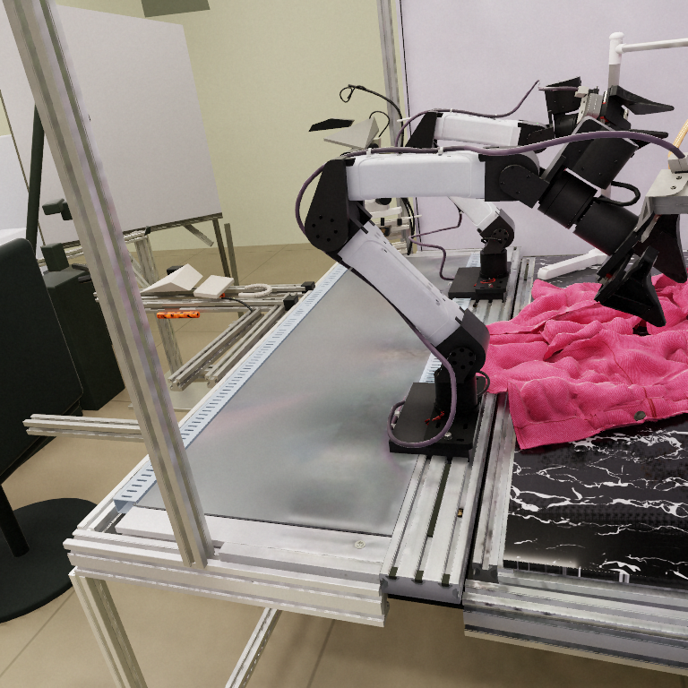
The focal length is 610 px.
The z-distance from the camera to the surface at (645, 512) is 0.7 m.
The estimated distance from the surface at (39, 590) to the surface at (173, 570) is 1.3 m.
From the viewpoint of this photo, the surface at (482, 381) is 1.0 m away.
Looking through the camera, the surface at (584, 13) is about 1.4 m away.
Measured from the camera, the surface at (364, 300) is 1.5 m away.
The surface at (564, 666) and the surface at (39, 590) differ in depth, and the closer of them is the surface at (564, 666).
